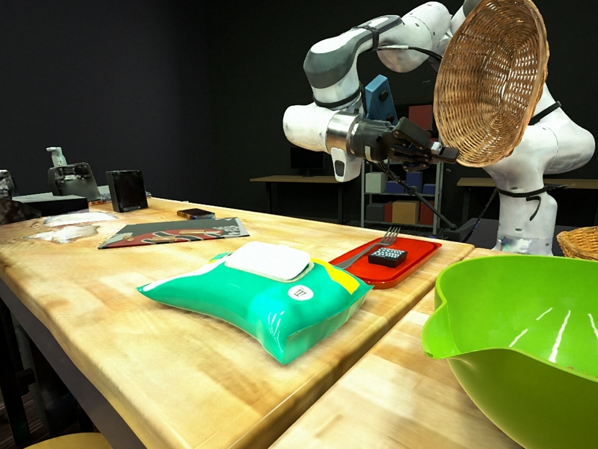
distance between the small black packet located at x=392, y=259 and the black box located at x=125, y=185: 93.9 centimetres
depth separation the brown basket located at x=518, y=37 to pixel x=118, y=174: 61.1 centimetres
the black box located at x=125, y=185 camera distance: 108.7 centimetres
